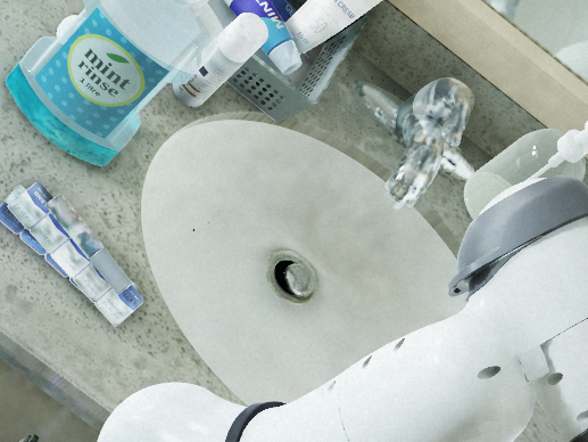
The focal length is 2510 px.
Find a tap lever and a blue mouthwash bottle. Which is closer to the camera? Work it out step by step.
Tap lever: at (452, 95), depth ≈ 243.6 cm
Blue mouthwash bottle: at (162, 40), depth ≈ 214.8 cm
Depths: 214.8 < 243.6
Closer to the camera: blue mouthwash bottle
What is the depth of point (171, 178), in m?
2.48
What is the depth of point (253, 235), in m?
2.57
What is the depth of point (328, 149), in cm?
250.1
